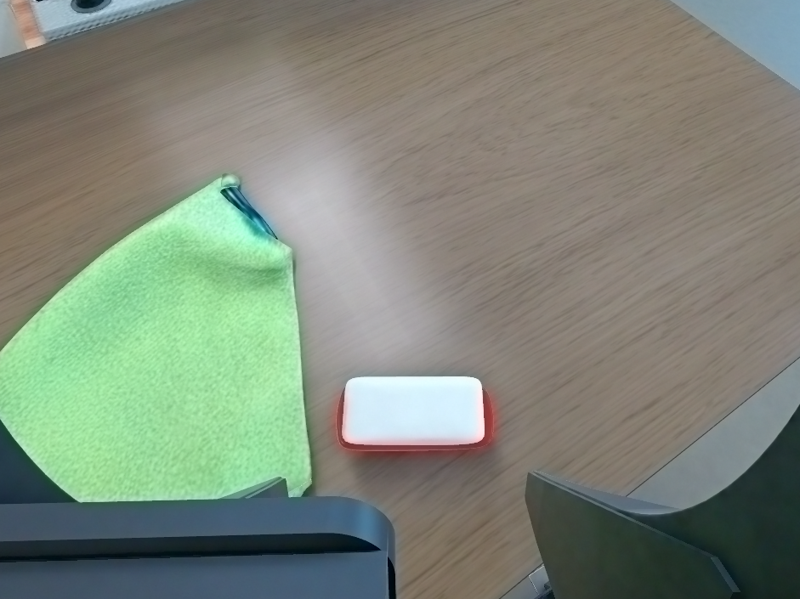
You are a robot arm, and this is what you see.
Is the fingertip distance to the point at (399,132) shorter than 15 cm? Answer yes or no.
no

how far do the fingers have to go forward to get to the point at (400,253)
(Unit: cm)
roughly 13.1 cm

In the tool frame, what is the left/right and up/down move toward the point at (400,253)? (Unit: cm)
left by 0.2 cm; up by 1.9 cm

